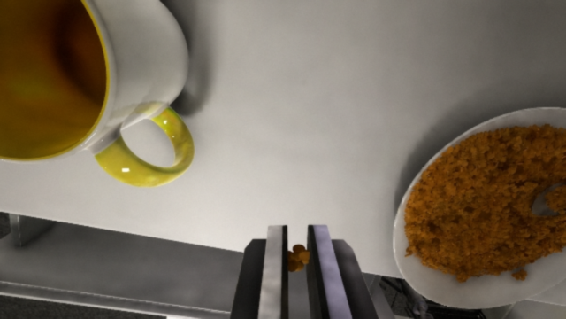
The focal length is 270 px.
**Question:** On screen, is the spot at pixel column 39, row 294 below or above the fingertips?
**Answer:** Below

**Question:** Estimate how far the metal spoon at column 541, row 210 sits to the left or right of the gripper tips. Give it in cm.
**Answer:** Right by 21 cm

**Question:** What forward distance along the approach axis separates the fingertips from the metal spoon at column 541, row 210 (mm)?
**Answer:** 115 mm

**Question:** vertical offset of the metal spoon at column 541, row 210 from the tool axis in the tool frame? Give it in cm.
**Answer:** Down by 6 cm

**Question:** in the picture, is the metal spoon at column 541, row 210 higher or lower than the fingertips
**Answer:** Higher

